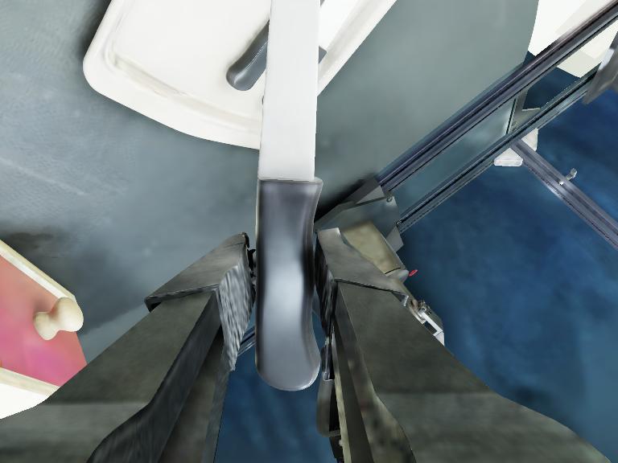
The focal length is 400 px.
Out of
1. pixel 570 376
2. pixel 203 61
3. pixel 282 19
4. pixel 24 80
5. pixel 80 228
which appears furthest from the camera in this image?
pixel 570 376

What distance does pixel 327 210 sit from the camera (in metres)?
0.48

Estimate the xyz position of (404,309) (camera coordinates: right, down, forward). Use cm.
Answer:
(1.7, 1.4, 6.9)

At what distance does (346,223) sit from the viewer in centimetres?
46.5

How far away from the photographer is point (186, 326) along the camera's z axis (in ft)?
0.22

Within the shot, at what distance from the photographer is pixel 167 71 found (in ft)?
0.75

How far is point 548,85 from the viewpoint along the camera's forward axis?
666 millimetres

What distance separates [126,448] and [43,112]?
0.22 m

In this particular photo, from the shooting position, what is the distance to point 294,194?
0.09 metres

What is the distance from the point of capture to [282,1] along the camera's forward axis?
0.08 metres

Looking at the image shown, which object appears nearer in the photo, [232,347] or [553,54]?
[232,347]

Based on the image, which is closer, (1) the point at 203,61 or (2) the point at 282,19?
(2) the point at 282,19

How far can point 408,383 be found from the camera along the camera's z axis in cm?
5.3

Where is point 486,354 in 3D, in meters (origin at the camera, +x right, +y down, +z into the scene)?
(0.264, 0.182, 0.595)

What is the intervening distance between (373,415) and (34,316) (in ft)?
0.89

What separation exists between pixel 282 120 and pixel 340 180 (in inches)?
13.99

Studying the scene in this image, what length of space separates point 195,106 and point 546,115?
1.836 ft
